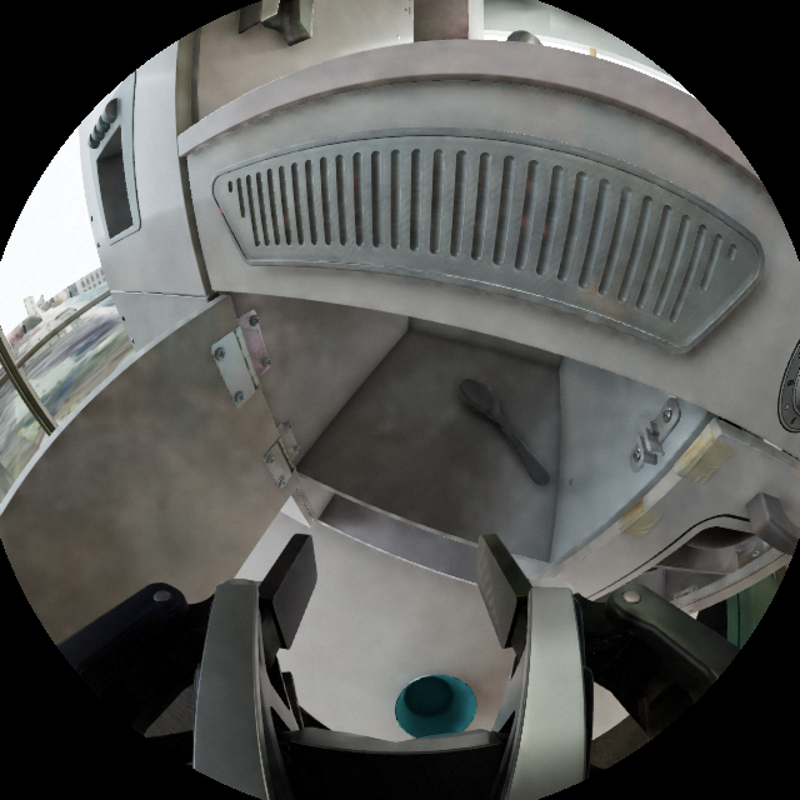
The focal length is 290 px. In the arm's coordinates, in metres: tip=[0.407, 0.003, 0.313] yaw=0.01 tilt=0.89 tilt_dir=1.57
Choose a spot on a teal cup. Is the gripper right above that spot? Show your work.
Teal cup: pixel (440, 698)
Where the gripper would land: (396, 617)
Error right in the picture ≈ 0.053 m
Error up in the picture ≈ -0.116 m
Picture right, in the arm's axes = (cos(yaw), sin(yaw)) = (cos(0.01), sin(0.01)) = (1.000, 0.010)
Picture up, in the arm's axes = (-sin(yaw), cos(yaw)) = (-0.010, 1.000)
Move = error right × picture right + error up × picture up = 0.053 × (1.000, 0.010) + (-0.116) × (-0.010, 1.000) = (0.054, -0.115) m
New position = tip + move = (0.407, 0.003) + (0.054, -0.115) = (0.461, -0.112) m
Length of the move = √(0.054² + (-0.115)²) = 0.127 m
Lined up (within 0.02 m)? 0.127 ≥ 0.02, so no
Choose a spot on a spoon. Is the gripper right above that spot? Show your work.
Spoon: pixel (471, 390)
Where the gripper would land: (396, 617)
Error right in the picture ≈ 0.088 m
Error up in the picture ≈ 0.219 m
Picture right, in the arm's axes = (cos(yaw), sin(yaw)) = (cos(0.01), sin(0.01)) = (1.000, 0.010)
Picture up, in the arm's axes = (-sin(yaw), cos(yaw)) = (-0.010, 1.000)
Move = error right × picture right + error up × picture up = 0.088 × (1.000, 0.010) + 0.219 × (-0.010, 1.000) = (0.086, 0.220) m
New position = tip + move = (0.407, 0.003) + (0.086, 0.220) = (0.493, 0.223) m
Length of the move = √(0.086² + 0.220²) = 0.236 m
Lined up (within 0.02 m)? 0.236 ≥ 0.02, so no
